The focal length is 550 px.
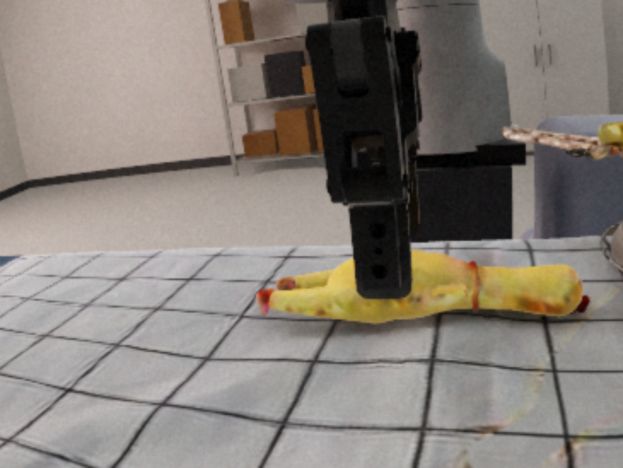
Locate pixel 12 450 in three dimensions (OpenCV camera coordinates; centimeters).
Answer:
(-10.5, 7.8, 16.7)

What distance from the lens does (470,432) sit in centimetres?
16.2

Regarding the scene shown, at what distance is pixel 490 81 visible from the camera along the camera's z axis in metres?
0.52

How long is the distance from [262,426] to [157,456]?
0.121 ft

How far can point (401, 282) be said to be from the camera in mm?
213

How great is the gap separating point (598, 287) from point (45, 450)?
0.25m

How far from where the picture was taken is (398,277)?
0.20m

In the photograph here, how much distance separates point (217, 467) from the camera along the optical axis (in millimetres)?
162

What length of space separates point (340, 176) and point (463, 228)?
38.1cm

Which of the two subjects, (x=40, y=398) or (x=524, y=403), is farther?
(x=40, y=398)

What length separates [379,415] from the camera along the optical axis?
0.18m

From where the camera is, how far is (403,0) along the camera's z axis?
1.614 ft

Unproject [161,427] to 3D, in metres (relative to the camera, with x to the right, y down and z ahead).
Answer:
(-0.051, 0.068, 0.180)

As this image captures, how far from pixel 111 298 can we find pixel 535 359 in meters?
0.22

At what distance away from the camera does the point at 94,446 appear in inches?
6.78
